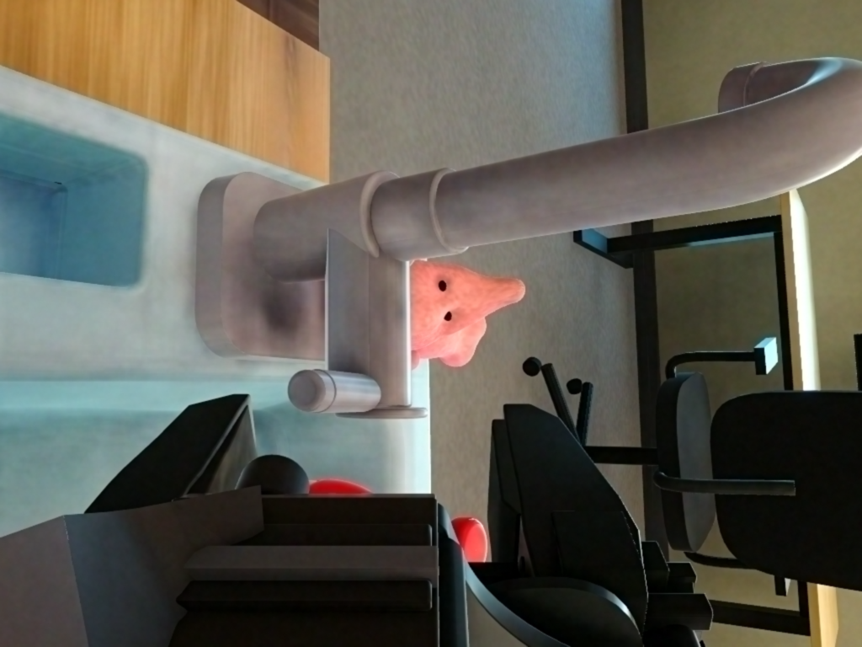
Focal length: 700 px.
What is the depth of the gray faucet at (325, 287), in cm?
19.0
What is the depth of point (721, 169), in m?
0.136
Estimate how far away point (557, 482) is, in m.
0.111
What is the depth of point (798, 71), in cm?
17.4
